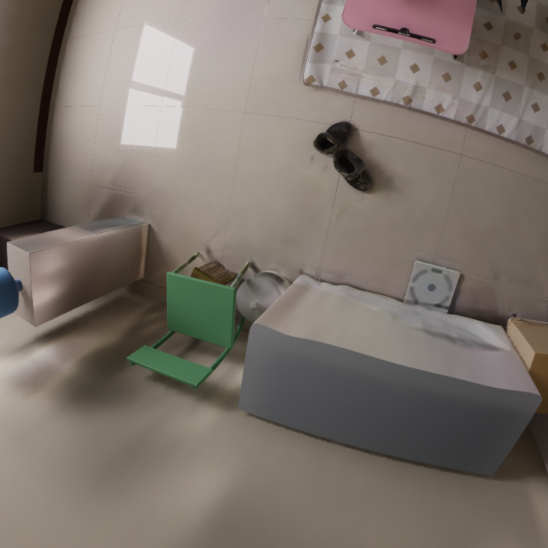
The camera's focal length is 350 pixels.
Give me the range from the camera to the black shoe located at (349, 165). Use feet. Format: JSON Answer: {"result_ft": 5.7}
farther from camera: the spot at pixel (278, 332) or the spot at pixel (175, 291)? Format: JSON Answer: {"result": "spot at pixel (175, 291)"}
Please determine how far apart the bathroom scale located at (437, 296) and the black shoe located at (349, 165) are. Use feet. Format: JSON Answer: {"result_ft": 2.7}
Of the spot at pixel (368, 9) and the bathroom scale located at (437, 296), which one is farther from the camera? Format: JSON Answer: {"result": "bathroom scale located at (437, 296)"}
